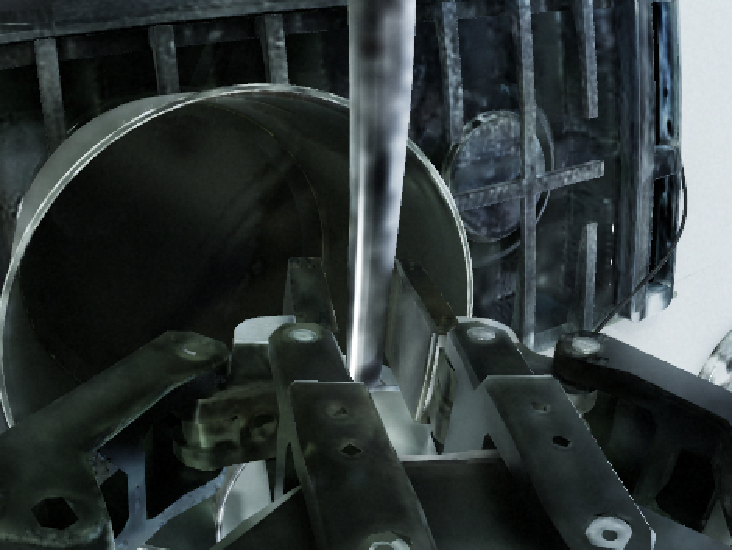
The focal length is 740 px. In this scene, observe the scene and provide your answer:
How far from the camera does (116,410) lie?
0.322 feet

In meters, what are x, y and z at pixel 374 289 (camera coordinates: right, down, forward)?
(0.002, 0.003, 0.155)

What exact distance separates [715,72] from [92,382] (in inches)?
25.94

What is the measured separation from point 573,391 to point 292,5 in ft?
0.997

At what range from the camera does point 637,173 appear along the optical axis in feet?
1.782

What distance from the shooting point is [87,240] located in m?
0.347

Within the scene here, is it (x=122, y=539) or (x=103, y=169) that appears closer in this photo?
(x=122, y=539)

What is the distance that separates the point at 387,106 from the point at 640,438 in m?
0.078

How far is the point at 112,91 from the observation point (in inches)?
15.22

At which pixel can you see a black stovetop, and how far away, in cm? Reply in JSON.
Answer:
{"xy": [97, 44], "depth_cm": 34.7}

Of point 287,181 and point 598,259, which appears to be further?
point 598,259

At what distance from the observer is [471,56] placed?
1.632 feet

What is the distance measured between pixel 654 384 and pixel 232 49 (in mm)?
354

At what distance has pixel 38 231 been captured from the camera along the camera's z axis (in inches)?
13.11

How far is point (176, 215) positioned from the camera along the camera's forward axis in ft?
1.199

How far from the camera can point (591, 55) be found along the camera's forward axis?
0.488m

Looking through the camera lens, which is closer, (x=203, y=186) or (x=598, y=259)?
(x=203, y=186)

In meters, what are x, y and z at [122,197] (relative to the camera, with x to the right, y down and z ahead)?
(-0.119, -0.037, 0.349)
